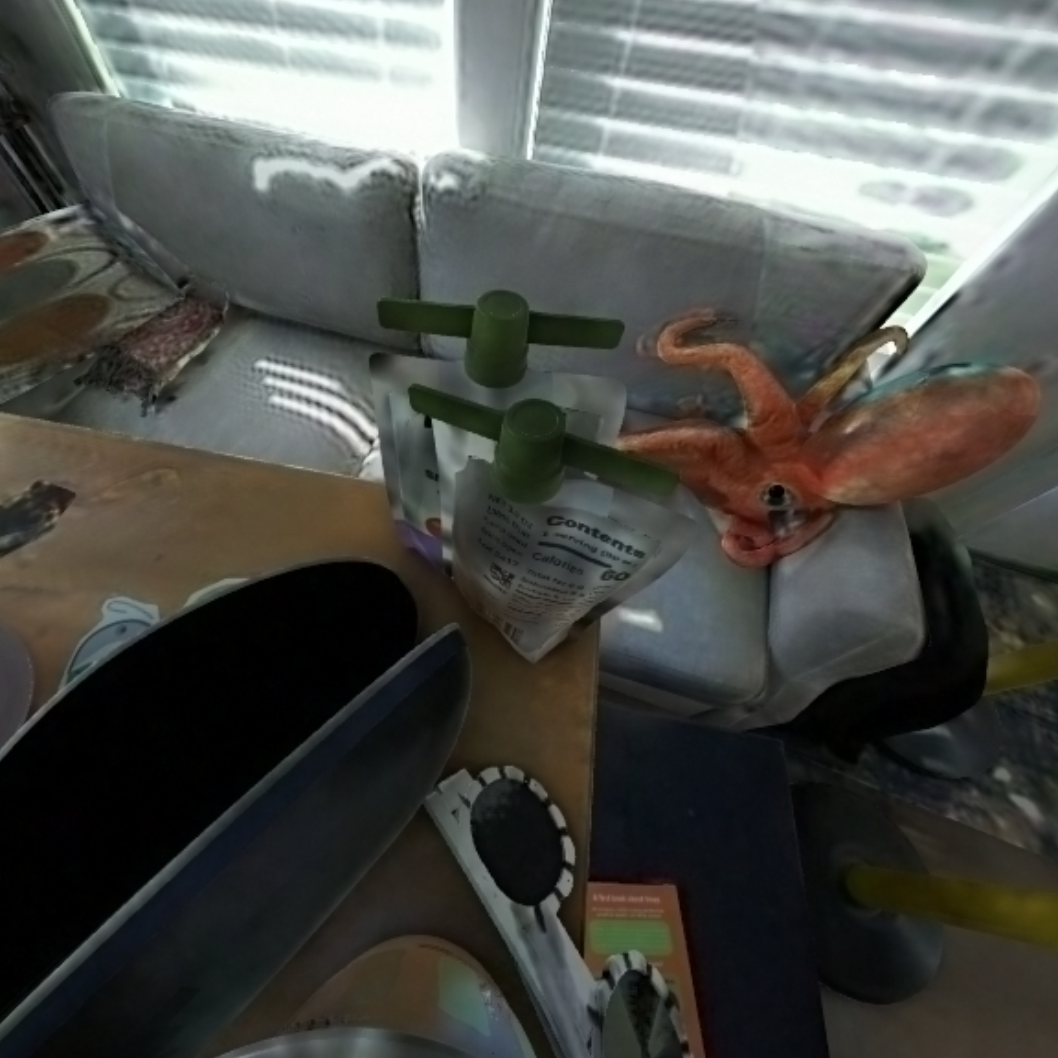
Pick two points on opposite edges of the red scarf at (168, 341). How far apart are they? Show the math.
Real size ≈ 37.2 cm
Edge pixels: (114, 396), (224, 286)
Apparent size = √((224 − 114)² + (396 − 286)²) = 156 px
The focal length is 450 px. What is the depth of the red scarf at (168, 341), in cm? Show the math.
Depth = focal length × real size / apparent size = 450 × 37.2 / 156 = 107.3 cm
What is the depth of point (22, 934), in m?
0.136
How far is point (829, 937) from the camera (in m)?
0.824
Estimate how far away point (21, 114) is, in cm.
118.9
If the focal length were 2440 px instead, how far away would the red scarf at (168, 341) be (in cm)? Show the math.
Depth = focal length × real size / apparent size = 2440 × 37.2 / 156 = 581.8 cm
